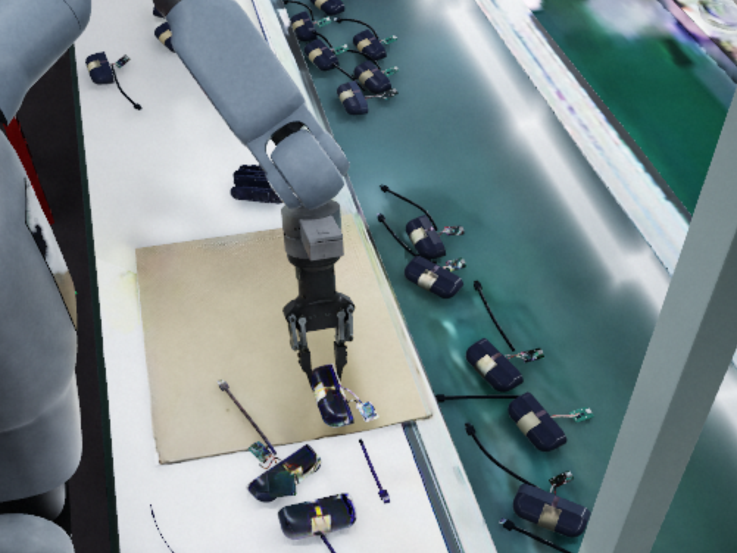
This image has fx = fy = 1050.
1. What's farther from the viewpoint: point (683,252) or point (568,474)?
point (568,474)
2. What's farther from the viewpoint: point (421,443) or point (261,190)?
point (261,190)
3. What's farther from the viewpoint: point (69,333) or point (472,550)?
point (472,550)
4. Length of the straight line joining point (421,443) and point (203,433)?
1.0 ft
5. Report the depth value at point (203,433).
4.6 ft
6. How far from point (568,474) is point (683,252)?
2.5 ft
